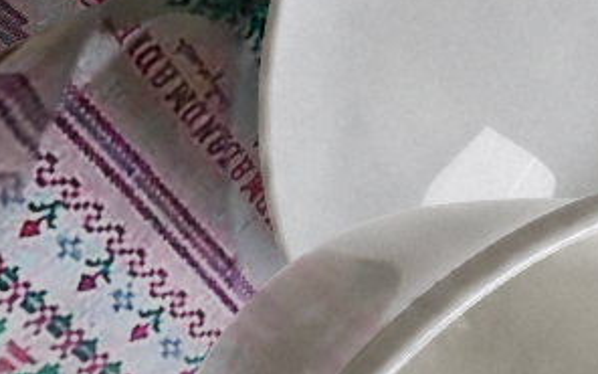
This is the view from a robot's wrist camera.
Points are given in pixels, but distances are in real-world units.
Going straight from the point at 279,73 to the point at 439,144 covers 2.6 inches.
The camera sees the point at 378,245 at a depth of 4.1 inches.
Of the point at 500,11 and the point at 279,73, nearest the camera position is the point at 279,73.
